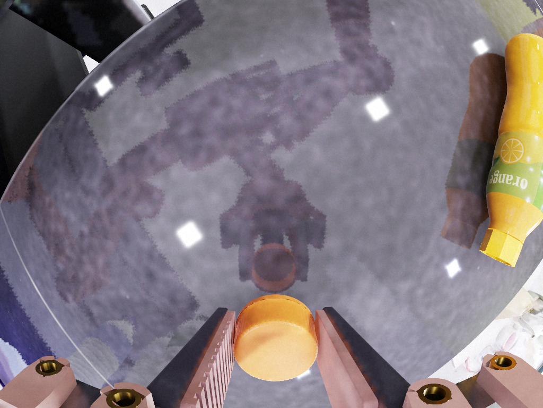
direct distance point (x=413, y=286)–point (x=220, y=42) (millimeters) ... 175
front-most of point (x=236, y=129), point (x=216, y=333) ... point (x=216, y=333)
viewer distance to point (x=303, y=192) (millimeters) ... 119
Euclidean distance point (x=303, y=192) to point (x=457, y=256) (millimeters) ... 110
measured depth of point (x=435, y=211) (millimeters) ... 120
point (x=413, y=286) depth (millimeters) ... 125
